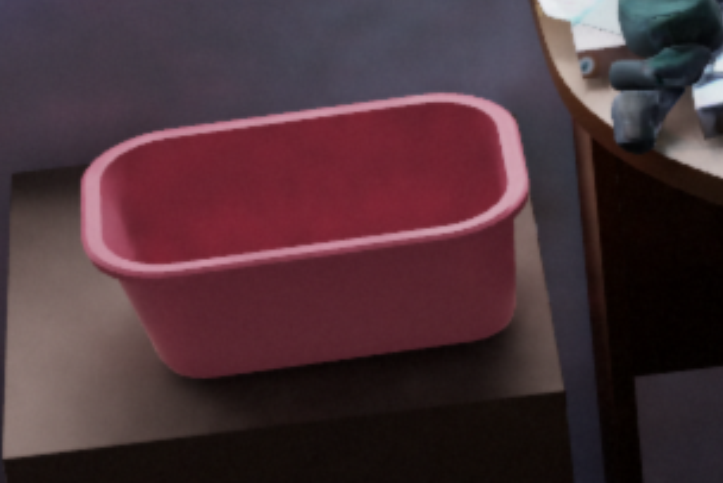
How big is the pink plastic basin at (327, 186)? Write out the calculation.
Real span ≈ 31.6 cm
Edge pixels: (97, 266), (525, 206)
Span in the image = √((525 - 97)² + (266 - 206)²) = 432 px
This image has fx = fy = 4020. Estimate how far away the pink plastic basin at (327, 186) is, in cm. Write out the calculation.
Distance from the camera = focal length × real span / span in the image = 4020 × 31.6 / 432 = 294.1 cm
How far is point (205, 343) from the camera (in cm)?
299.4
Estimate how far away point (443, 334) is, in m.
3.024
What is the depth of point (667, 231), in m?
3.373
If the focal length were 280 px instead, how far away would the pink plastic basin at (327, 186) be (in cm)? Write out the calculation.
Distance from the camera = focal length × real span / span in the image = 280 × 31.6 / 432 = 20.5 cm
